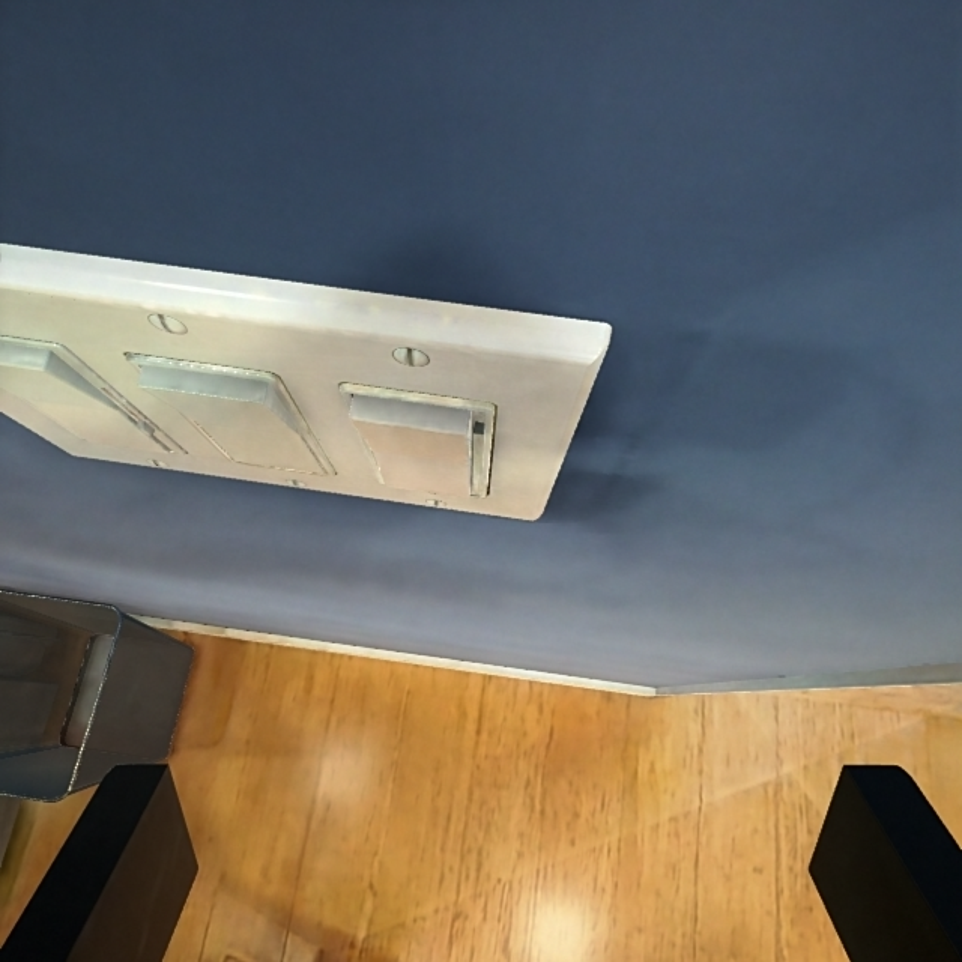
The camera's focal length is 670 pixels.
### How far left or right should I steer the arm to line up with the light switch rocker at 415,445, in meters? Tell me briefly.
Approximately 0.02 meters to the left.

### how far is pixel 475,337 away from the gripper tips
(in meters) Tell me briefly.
roughly 0.07 meters

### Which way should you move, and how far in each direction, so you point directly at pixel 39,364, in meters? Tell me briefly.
0.10 meters to the left and 0.04 meters up.

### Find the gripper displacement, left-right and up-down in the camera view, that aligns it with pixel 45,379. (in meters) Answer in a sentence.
0.10 meters to the left and 0.03 meters up should do it.

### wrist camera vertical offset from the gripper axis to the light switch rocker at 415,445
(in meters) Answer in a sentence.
The light switch rocker at 415,445 is 0.02 meters up.

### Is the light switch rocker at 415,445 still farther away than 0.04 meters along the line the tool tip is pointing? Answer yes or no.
Yes.

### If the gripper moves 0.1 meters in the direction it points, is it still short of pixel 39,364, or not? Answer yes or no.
No.

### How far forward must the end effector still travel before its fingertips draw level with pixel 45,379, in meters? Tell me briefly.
0.07 meters or so.

